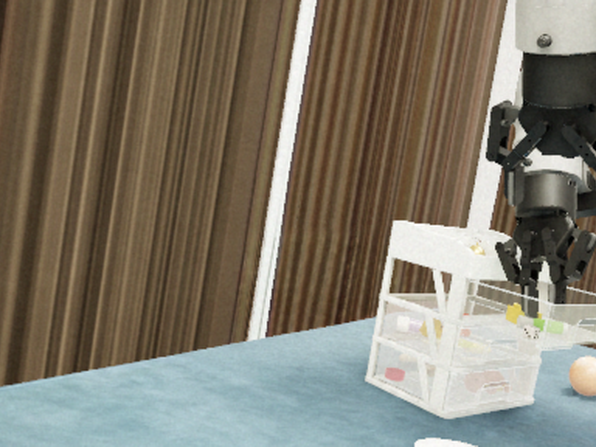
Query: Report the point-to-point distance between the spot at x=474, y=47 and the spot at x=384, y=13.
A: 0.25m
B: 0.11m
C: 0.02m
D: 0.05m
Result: A
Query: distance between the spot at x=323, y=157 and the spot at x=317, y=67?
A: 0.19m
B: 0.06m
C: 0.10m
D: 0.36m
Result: A
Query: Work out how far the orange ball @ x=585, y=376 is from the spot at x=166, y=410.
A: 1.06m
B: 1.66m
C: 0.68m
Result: C
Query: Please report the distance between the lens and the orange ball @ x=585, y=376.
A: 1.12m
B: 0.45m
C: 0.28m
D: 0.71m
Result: A
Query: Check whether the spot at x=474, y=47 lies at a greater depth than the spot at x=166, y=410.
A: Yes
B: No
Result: A
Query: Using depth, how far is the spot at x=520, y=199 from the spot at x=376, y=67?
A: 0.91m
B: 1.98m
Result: A
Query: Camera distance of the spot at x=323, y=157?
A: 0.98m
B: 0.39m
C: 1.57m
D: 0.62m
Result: C
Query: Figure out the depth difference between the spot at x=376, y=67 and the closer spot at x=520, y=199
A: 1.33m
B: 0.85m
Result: B
